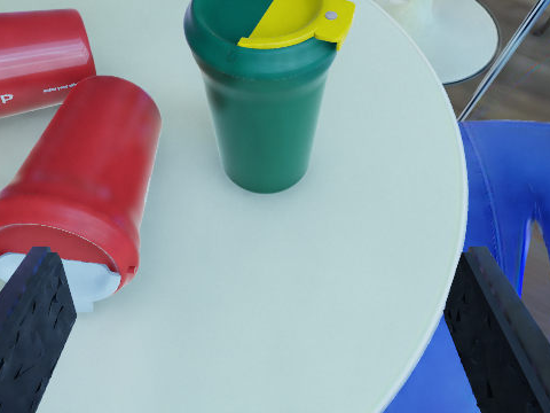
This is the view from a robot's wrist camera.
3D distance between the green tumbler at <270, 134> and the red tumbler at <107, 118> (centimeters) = 10.2
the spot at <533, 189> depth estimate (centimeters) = 46.7
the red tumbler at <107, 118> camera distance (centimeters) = 30.2
